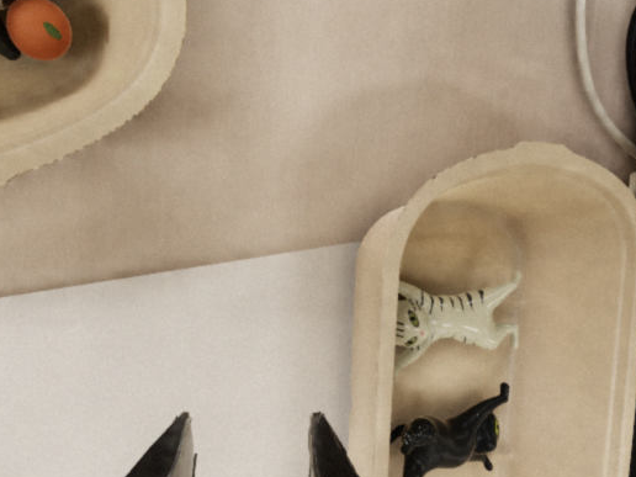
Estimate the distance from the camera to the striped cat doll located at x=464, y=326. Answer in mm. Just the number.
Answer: 191
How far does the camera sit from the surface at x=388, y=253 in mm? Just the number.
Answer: 140
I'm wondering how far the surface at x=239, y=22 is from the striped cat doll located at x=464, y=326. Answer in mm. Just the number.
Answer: 135
